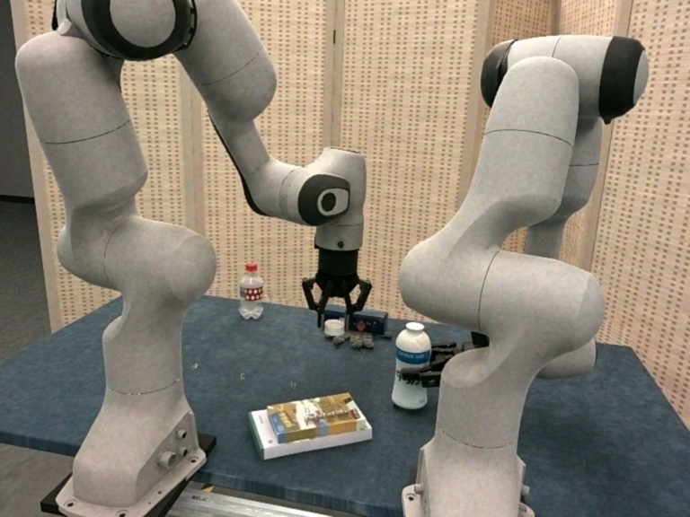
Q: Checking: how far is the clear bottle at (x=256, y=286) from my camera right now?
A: Around 1.392 metres
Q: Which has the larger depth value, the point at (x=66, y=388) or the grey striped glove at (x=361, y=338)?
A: The grey striped glove at (x=361, y=338)
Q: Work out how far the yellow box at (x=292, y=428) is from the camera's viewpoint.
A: Around 0.890 metres
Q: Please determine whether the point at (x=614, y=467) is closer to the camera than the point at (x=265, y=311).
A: Yes
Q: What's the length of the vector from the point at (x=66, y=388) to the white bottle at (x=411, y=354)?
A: Around 0.689 metres
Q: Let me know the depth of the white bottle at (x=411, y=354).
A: Around 0.982 metres
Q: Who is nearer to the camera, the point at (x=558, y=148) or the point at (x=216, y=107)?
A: The point at (x=558, y=148)
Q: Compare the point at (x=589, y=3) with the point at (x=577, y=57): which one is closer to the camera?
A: The point at (x=577, y=57)
